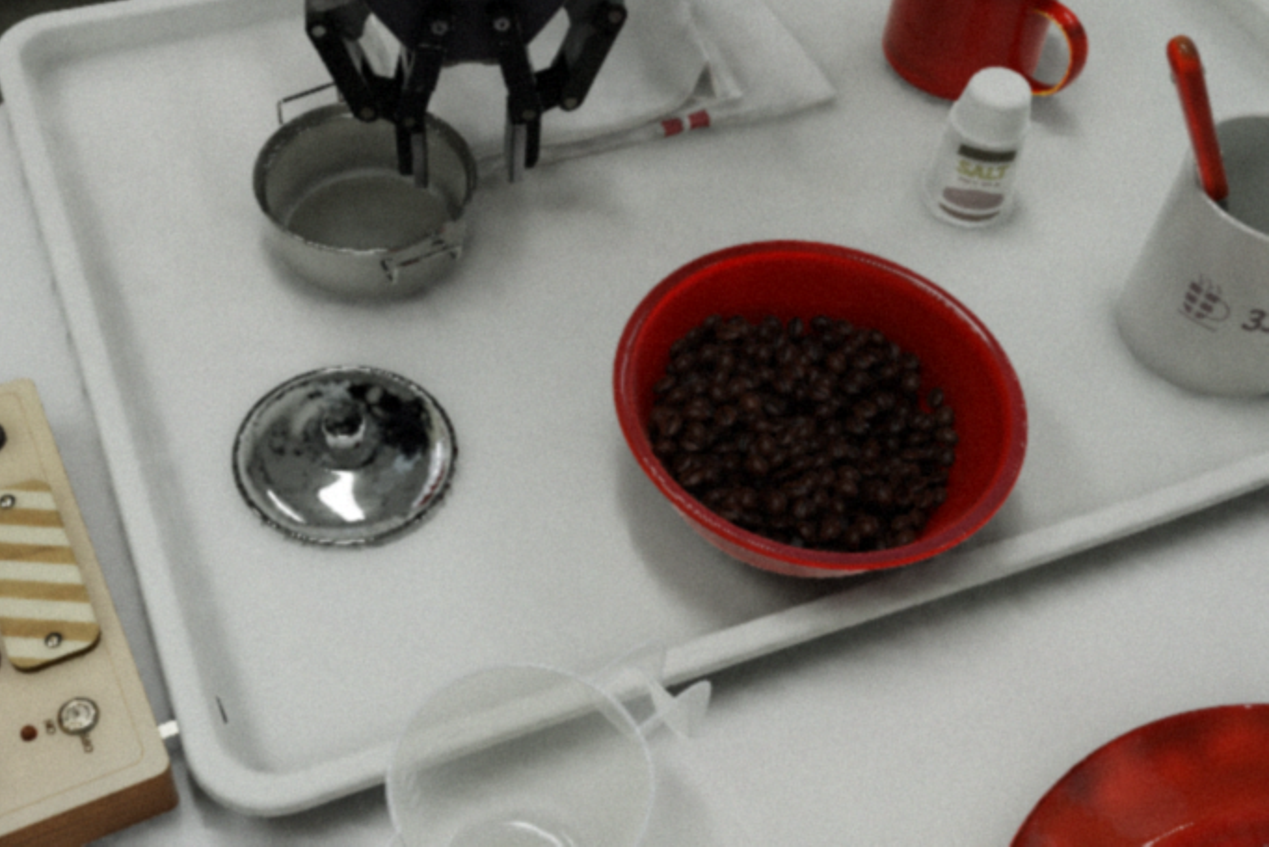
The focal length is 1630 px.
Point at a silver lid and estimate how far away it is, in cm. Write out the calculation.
Location: (354, 443)
Endpoints: (230, 457), (457, 457)
Span in the image = 457 - 230 = 227 px
True span ≈ 9.3 cm
Depth = focal length × true span / span in the image = 1630 × 9.3 / 227 = 66.8 cm
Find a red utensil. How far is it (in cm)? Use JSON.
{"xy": [1199, 110], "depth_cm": 62.4}
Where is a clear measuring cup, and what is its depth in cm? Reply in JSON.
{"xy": [559, 771], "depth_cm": 56.5}
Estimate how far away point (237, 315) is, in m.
0.72
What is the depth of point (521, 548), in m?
0.65
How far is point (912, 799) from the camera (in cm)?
59.5
